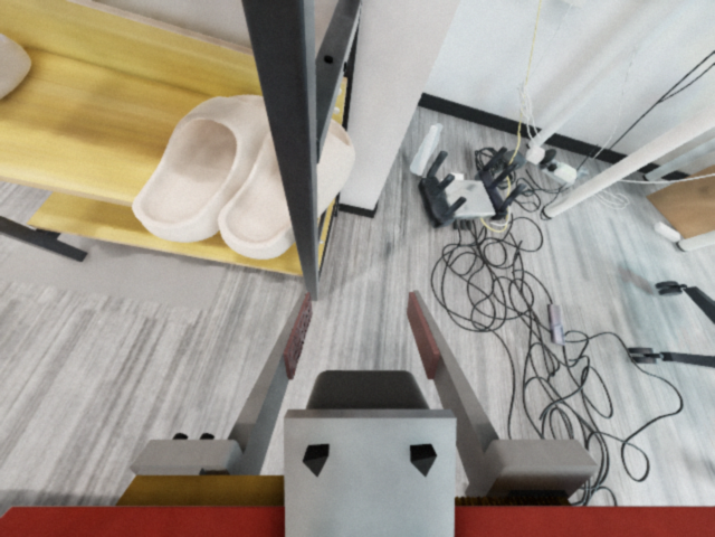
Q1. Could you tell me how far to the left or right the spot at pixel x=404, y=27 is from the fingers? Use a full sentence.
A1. The left/right displacement of the spot at pixel x=404, y=27 relative to the tool tip is 6.6 centimetres to the right.

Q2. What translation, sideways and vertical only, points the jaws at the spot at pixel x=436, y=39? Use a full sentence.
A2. Before approaching the spot at pixel x=436, y=39, the arm must first move 11.3 centimetres to the right and 24.9 centimetres up.

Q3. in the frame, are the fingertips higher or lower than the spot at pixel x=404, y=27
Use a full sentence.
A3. In the frame, the fingertips appear lower than the spot at pixel x=404, y=27.

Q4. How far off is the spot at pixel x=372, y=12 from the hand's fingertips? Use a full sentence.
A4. Measured at the fingertips, my distance to the spot at pixel x=372, y=12 is 40.5 centimetres.

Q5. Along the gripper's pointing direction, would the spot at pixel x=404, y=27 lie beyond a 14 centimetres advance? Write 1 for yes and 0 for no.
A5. 1

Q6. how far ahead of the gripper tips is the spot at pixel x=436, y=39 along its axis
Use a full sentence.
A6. The remaining forward travel before the fingers are even with the spot at pixel x=436, y=39 is 30.3 centimetres.

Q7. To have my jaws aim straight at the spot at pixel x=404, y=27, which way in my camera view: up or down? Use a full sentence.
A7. In the camera picture, the vertical way to aim at the spot at pixel x=404, y=27 is up.

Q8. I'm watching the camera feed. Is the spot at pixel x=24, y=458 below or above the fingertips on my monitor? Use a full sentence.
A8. The spot at pixel x=24, y=458 appears below the fingertips in the image.

